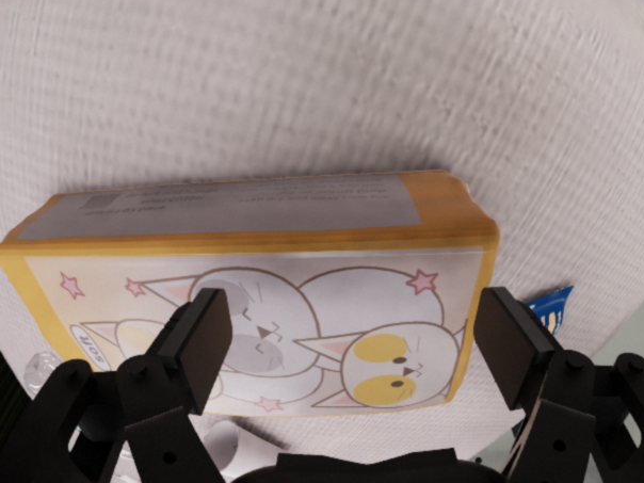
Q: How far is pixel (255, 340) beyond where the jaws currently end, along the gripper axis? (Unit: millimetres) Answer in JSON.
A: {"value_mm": 25}
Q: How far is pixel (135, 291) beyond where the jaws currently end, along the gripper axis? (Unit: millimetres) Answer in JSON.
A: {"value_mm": 18}
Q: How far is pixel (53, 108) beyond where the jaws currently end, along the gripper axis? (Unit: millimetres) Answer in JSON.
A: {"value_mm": 71}
